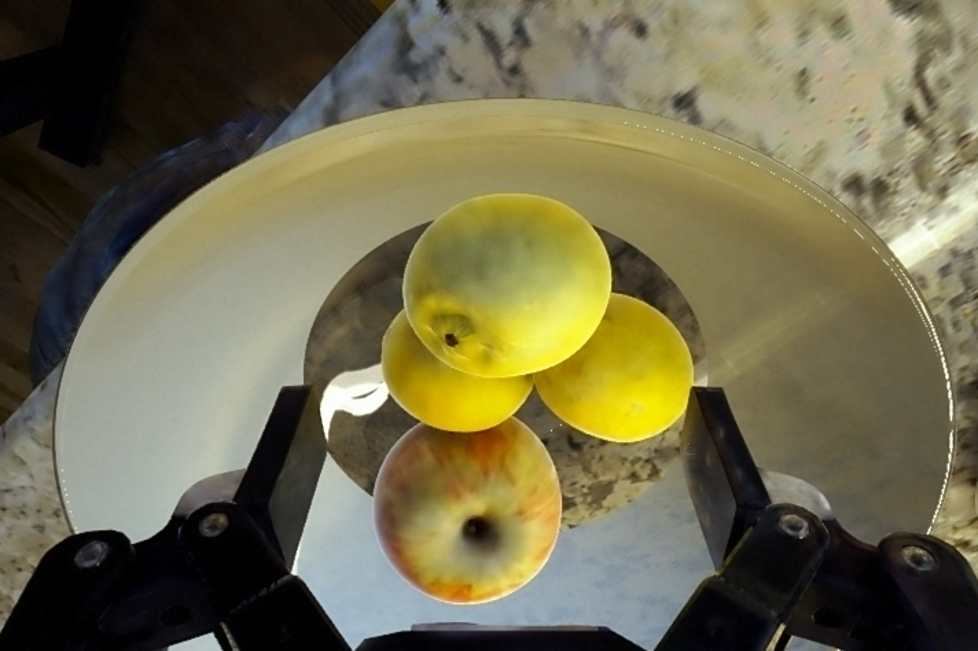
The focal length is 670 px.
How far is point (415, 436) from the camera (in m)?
0.280
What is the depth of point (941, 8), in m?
0.236
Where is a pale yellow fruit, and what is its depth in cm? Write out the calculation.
Pixel: (489, 253)
Edges: (402, 285), (610, 285)
Apparent size = 610 − 402 = 208 px
Actual size ≈ 6.6 cm
Distance from the camera = focal length × actual size ÷ apparent size = 670 × 6.6 ÷ 208 = 21.3 cm
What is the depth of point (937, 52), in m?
0.244
